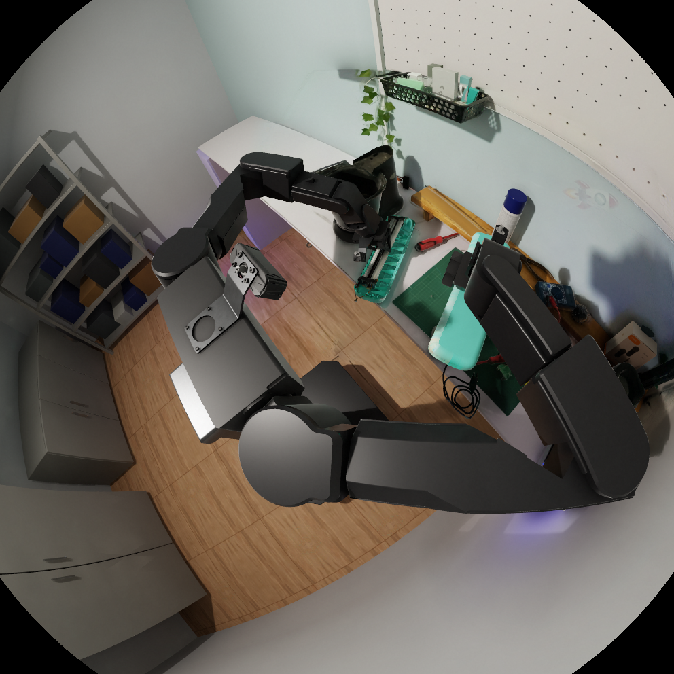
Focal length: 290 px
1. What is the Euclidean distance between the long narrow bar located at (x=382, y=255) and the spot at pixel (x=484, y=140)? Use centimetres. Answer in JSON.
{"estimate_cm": 45.9}
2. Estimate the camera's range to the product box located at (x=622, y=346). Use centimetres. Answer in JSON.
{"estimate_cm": 49.0}
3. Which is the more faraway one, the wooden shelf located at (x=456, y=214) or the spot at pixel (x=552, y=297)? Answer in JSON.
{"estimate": "wooden shelf located at (x=456, y=214)"}
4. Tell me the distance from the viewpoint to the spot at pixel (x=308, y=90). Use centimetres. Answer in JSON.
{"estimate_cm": 93.3}
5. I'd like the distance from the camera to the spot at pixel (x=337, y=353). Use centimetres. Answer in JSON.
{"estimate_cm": 182.7}
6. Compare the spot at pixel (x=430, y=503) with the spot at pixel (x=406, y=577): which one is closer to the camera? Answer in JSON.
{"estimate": "spot at pixel (x=430, y=503)"}
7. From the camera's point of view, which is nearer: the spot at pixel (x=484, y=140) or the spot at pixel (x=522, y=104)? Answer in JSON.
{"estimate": "spot at pixel (x=522, y=104)"}
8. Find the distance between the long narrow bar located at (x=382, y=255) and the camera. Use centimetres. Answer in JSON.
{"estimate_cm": 81.1}
